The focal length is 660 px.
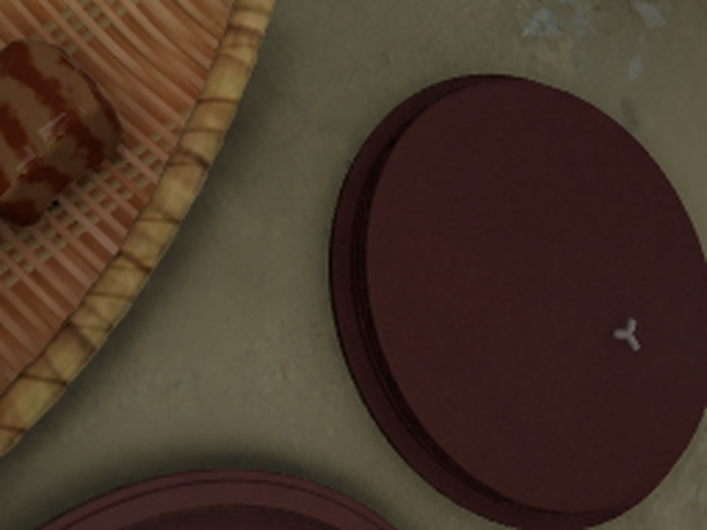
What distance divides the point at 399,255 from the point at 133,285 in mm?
75

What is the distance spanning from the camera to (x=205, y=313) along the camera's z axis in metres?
0.165

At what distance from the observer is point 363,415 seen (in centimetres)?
17.8

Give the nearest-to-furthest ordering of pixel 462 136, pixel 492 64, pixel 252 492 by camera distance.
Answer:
pixel 252 492, pixel 462 136, pixel 492 64

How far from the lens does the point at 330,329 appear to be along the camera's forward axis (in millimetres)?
180

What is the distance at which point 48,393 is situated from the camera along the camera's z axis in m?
0.122

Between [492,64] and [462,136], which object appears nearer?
[462,136]

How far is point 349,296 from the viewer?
18.0 cm

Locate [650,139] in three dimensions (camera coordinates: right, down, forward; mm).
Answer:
(109, -47, 256)

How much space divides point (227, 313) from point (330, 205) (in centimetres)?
4.4

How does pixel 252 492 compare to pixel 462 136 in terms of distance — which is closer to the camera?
pixel 252 492

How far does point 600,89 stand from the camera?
0.820 ft

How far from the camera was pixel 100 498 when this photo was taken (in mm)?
135

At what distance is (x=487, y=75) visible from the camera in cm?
22.1

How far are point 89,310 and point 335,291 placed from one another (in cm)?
7.0

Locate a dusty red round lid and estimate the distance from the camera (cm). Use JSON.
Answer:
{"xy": [484, 338], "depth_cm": 18.7}

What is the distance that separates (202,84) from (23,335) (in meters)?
0.064

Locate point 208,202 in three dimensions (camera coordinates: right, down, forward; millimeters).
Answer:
(-39, -16, 172)
